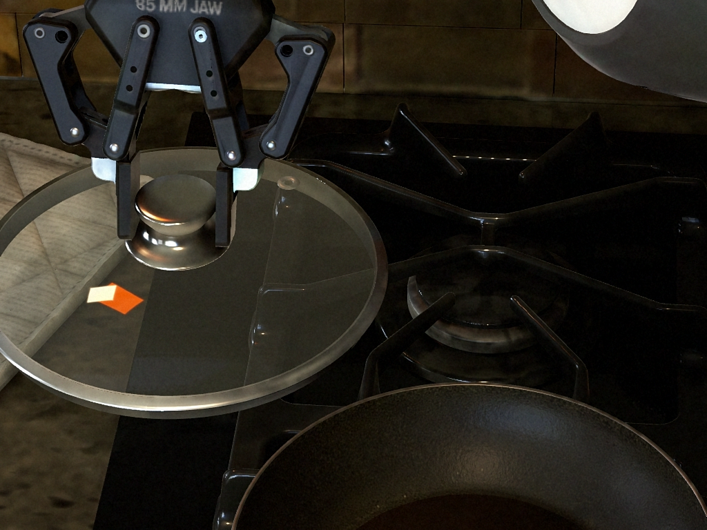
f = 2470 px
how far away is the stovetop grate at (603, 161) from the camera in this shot 1324 mm
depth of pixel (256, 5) 1087 mm
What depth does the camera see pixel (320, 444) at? 1073 mm
